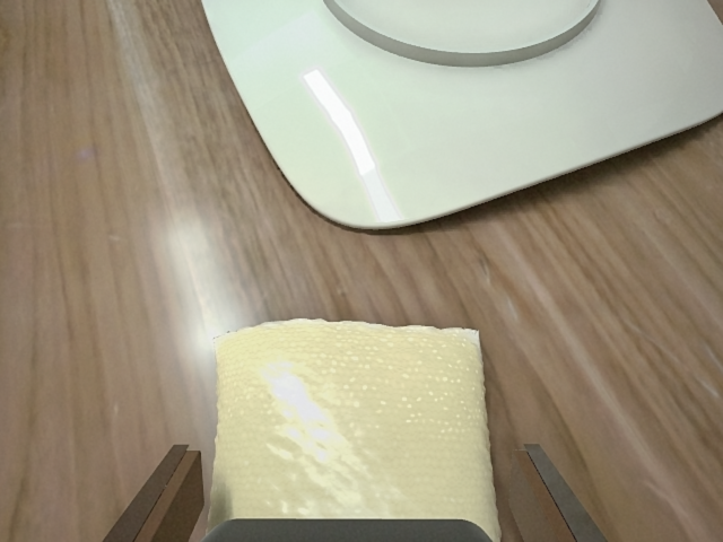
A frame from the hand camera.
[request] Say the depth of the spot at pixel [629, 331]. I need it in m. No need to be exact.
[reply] ~0.18 m
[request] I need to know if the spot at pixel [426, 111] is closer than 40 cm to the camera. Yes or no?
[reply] yes
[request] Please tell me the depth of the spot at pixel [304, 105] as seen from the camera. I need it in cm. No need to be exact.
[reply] ~21 cm
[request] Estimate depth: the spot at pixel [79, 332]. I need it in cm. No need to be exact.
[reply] ~18 cm
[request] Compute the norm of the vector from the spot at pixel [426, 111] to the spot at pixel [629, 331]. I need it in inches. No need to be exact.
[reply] ~4 in
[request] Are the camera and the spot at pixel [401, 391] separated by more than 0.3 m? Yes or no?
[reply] no
